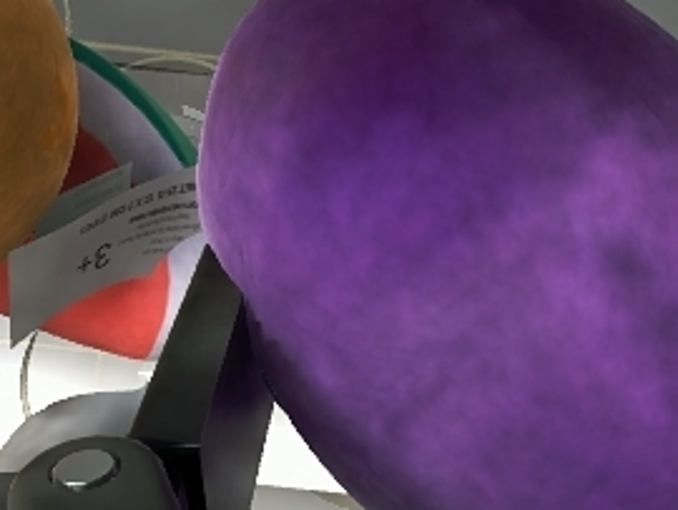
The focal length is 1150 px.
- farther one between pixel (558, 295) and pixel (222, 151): pixel (222, 151)
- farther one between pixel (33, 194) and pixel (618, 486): pixel (33, 194)
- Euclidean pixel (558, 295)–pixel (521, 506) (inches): 0.8
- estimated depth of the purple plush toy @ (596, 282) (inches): 3.9
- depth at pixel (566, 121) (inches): 4.1
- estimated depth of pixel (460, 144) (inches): 4.1
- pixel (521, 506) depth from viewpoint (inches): 4.2
